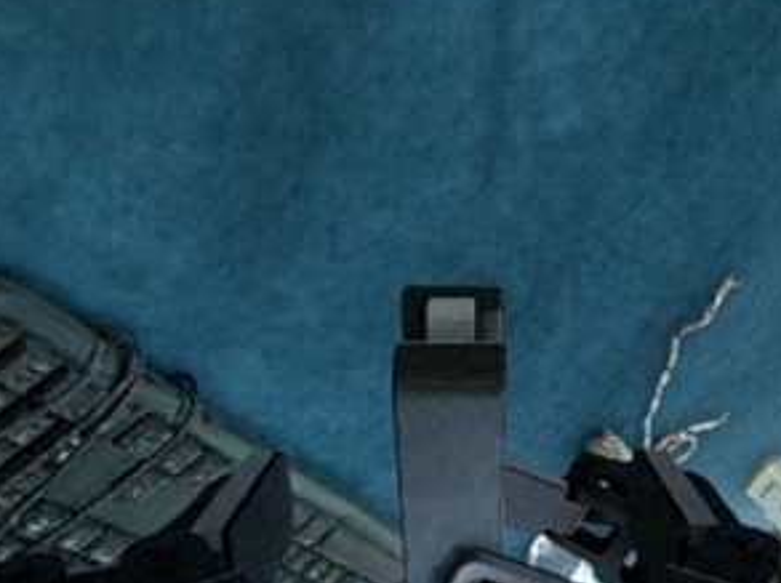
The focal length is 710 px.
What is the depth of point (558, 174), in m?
0.37
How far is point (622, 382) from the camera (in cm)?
55.8
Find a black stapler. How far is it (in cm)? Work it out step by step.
Location: (467, 512)
Edges: (397, 463), (505, 463)
Size in the image = 505 − 397 = 108 px
Real size ≈ 2.7 cm
Distance from the camera = focal length × real size / size in the image = 710 × 2.7 / 108 = 17.8 cm
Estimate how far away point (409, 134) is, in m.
0.31
